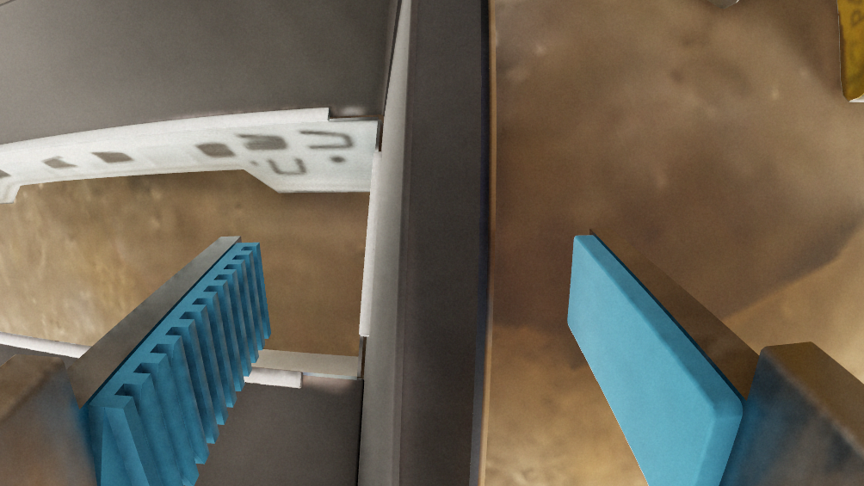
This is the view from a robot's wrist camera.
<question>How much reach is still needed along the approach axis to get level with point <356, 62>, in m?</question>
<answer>0.036 metres</answer>
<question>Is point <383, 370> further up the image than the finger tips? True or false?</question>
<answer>false</answer>
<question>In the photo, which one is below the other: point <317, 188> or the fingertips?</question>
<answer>the fingertips</answer>
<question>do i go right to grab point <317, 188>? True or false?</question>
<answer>false</answer>
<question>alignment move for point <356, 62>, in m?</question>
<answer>left: 0.013 metres, then up: 0.035 metres</answer>
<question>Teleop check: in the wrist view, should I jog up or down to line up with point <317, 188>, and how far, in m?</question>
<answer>up: 0.002 metres</answer>
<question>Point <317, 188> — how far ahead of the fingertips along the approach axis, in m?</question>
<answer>0.059 metres</answer>
